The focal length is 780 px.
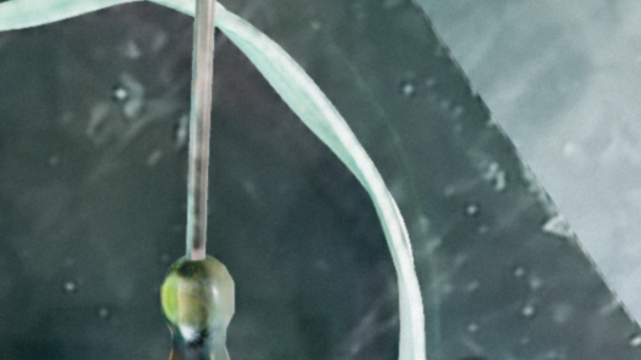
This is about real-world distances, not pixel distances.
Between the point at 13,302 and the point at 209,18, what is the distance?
106 mm

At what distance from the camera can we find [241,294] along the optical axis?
8.04 inches

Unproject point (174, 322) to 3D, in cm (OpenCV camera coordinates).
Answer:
(-2.7, 2.6, 14.1)

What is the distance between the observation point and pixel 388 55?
7.82 inches

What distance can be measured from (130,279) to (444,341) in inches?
3.36

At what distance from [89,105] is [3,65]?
2.3 centimetres

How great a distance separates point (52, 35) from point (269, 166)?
0.063m

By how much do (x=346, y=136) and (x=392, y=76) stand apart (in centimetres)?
2.5

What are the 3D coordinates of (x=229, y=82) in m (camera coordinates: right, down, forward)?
(-0.023, -0.025, 0.194)

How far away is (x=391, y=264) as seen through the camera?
20.8 centimetres

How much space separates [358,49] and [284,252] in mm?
55

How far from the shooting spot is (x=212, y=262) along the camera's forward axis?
0.144 m

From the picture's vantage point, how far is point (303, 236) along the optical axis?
0.204m

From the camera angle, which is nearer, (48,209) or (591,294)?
(48,209)

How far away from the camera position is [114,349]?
0.202 metres

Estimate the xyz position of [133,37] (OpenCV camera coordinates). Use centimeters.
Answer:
(-4.6, -3.6, 18.9)

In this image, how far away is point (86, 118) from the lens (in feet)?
0.627

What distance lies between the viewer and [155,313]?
202 millimetres

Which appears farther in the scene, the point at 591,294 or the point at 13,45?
the point at 591,294

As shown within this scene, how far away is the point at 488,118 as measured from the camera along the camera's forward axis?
0.672 feet
